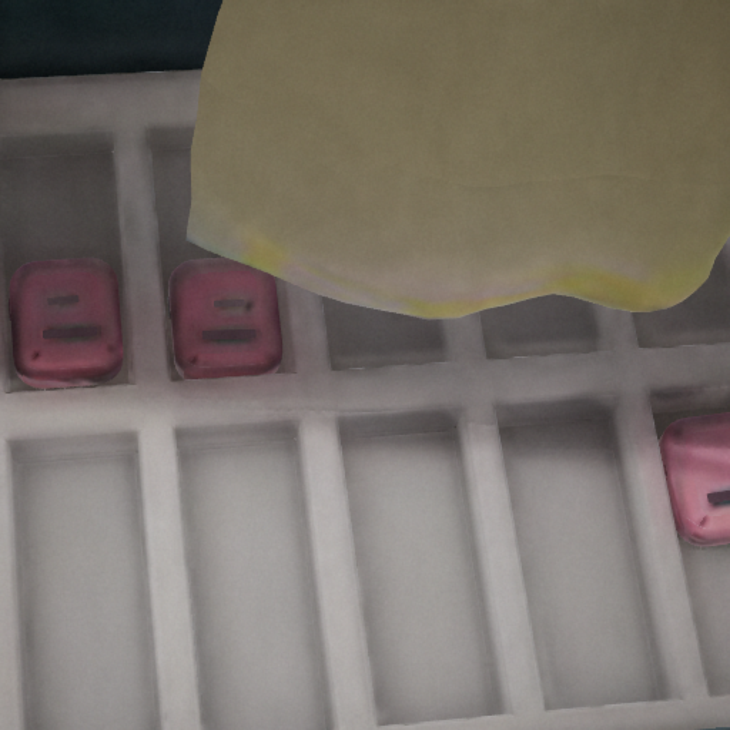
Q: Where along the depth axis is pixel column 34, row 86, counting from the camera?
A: 816 mm.
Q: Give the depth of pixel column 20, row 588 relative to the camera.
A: 752 mm.
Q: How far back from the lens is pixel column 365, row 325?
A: 808 mm.
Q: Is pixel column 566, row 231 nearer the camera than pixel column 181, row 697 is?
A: Yes.
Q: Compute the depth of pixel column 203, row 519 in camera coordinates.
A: 771 mm.
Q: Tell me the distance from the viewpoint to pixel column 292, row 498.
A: 777 mm.
